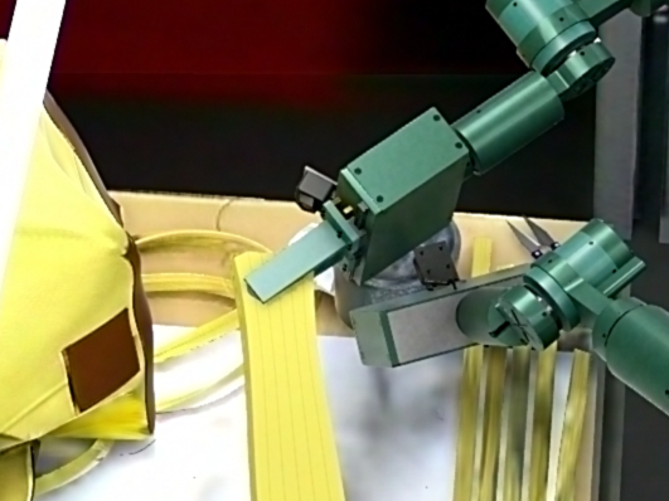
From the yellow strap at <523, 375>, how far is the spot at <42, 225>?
From the yellow strap at <523, 375> to the spot at <42, 225> it is 1.4 ft.

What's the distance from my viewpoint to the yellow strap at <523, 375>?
Measured from the camera, the yellow strap at <523, 375> is 15.0 ft away.

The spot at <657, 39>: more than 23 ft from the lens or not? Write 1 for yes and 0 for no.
0

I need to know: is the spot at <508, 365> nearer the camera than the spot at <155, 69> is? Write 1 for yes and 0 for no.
1

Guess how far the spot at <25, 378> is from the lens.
The camera sees the spot at <25, 378> at a depth of 14.3 ft.

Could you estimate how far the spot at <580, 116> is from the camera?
Along the camera's viewing axis, the spot at <580, 116> is 19.2 ft out.

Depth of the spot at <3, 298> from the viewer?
From the lens, the spot at <3, 298> is about 14.3 ft away.

